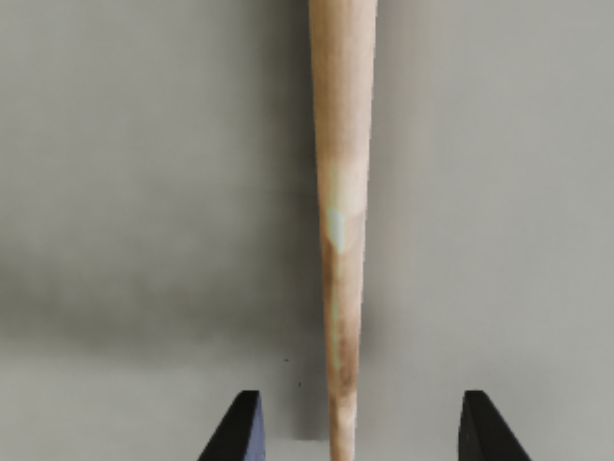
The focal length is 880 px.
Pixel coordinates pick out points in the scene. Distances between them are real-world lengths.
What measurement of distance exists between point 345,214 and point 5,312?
0.199ft

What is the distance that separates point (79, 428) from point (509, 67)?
104 mm

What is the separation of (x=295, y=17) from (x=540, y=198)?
4.2 cm

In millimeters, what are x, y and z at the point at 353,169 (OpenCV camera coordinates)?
(6, -7, 109)

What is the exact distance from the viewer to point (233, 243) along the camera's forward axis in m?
0.128

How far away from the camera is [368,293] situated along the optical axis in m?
0.135

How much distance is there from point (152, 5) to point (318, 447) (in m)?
0.093

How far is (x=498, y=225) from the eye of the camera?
12.4 centimetres

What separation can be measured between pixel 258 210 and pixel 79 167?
0.079 feet

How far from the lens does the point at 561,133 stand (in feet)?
0.370

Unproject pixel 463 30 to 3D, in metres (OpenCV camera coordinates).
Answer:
(0.018, -0.023, 0.103)

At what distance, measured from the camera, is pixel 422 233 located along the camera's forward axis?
12.6 centimetres

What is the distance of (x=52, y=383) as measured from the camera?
0.153 m

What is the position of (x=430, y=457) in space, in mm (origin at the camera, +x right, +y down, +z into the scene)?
(24, 44, 167)

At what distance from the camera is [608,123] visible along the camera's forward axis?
11.1cm

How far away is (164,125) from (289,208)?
0.067 ft

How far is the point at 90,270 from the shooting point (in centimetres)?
13.3

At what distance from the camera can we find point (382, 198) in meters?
0.121
